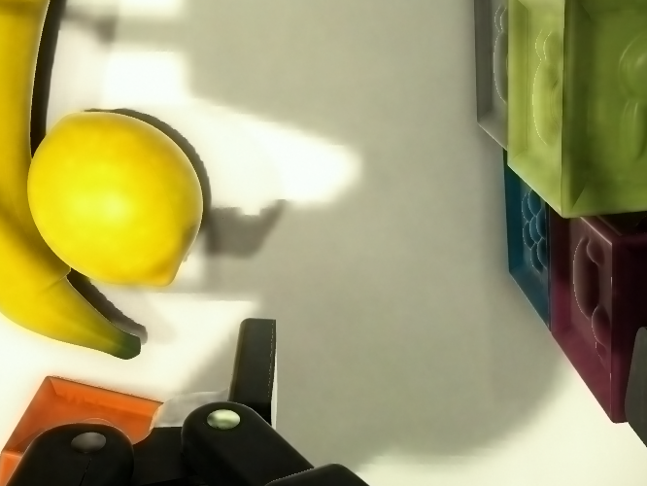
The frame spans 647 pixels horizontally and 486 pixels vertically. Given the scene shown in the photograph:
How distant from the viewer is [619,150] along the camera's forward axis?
0.640ft

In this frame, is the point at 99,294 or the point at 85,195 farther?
the point at 99,294

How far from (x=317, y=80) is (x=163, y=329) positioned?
116 millimetres

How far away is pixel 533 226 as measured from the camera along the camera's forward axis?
0.280m

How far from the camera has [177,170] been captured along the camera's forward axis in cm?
26.1

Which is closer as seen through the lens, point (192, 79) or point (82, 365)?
point (192, 79)

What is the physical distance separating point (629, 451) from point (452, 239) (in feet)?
0.419

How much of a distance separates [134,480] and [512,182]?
219 mm

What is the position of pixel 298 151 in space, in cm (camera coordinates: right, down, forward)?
(-0.9, -3.4, 29.7)

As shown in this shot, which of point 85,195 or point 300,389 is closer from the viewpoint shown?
point 85,195

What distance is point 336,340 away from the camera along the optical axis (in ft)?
1.064

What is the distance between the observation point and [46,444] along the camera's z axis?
4.27 inches

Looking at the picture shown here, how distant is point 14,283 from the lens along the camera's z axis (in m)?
0.275

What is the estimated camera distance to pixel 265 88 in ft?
0.948

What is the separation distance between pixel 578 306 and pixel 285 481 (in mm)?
172

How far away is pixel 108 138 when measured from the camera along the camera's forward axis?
0.252m

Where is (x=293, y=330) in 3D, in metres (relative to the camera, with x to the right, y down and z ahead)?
(-0.012, 0.035, 0.322)
